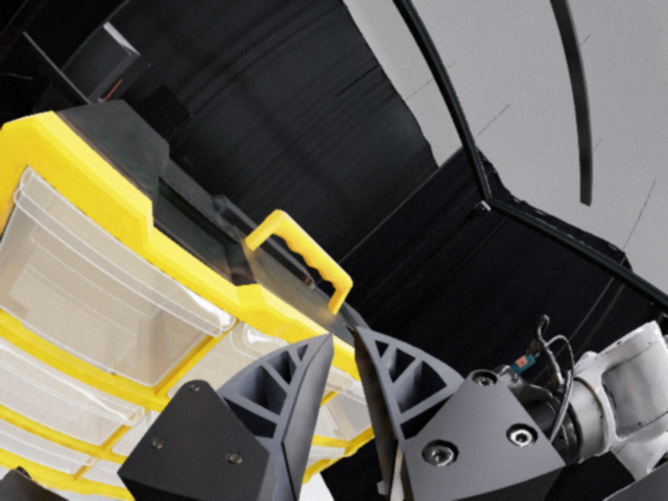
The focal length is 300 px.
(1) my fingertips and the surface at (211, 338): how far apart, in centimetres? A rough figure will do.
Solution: Roughly 7 cm.
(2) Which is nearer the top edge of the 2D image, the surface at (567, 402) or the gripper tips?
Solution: The gripper tips are closer to the top edge than the surface at (567, 402).
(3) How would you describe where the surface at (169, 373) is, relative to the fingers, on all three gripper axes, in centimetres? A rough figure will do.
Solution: The move is 10 cm left, 4 cm down and 2 cm forward.
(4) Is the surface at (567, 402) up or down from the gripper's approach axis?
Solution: In the gripper's own frame, pointing straight at the surface at (567, 402) requires the gripper to move down.
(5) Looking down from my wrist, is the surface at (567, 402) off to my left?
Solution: no
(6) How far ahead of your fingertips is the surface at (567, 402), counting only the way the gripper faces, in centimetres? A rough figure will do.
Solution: 3 cm along the approach axis.
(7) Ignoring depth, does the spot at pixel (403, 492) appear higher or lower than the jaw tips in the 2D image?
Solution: In the 2D image, the spot at pixel (403, 492) appears lower than the jaw tips.
